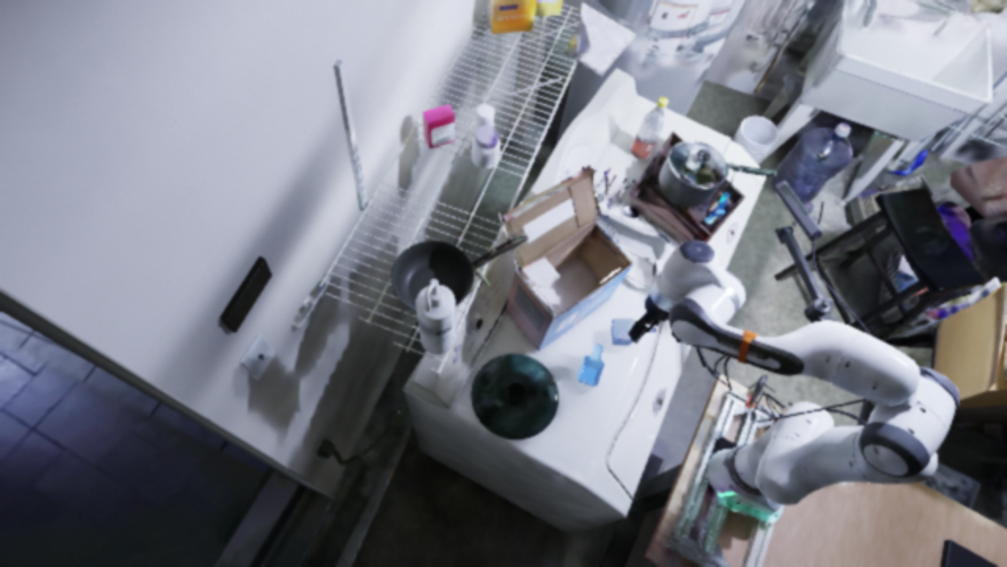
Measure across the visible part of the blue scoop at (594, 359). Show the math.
Actual span ≈ 11.7 cm
Edges: (586, 384), (599, 345)
Apparent span = √((599 − 586)² + (384 − 345)²) = 41 px
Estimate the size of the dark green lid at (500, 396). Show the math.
Actual span ≈ 24.4 cm
Edges: (470, 396), (558, 396)
Apparent span = 558 − 470 = 88 px
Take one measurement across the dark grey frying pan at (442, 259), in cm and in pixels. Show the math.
Actual span ≈ 13.2 cm
Edges: (458, 247), (462, 302)
Apparent span = √((462 − 458)² + (302 − 247)²) = 55 px
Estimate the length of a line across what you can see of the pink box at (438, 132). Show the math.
Actual span ≈ 11.0 cm
Edges: (438, 107), (438, 146)
Apparent span = 146 − 107 = 39 px
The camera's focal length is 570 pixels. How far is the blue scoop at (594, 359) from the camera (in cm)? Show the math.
Depth = focal length × actual span / apparent span = 570 × 11.7 / 41 = 162.7 cm
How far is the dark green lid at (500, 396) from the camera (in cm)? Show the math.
Depth = focal length × actual span / apparent span = 570 × 24.4 / 88 = 158.0 cm
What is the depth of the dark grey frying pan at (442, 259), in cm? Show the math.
Depth = focal length × actual span / apparent span = 570 × 13.2 / 55 = 136.8 cm
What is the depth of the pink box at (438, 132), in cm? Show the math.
Depth = focal length × actual span / apparent span = 570 × 11.0 / 39 = 160.8 cm
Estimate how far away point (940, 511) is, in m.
1.662
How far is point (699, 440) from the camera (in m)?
1.695
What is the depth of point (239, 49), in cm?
81.0
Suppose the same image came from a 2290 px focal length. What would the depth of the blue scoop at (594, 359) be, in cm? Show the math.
Depth = focal length × actual span / apparent span = 2290 × 11.7 / 41 = 653.5 cm
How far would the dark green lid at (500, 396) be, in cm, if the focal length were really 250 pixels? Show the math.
Depth = focal length × actual span / apparent span = 250 × 24.4 / 88 = 69.3 cm
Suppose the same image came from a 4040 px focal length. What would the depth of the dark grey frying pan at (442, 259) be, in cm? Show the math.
Depth = focal length × actual span / apparent span = 4040 × 13.2 / 55 = 969.6 cm
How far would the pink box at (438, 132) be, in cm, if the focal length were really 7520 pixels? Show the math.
Depth = focal length × actual span / apparent span = 7520 × 11.0 / 39 = 2121.0 cm
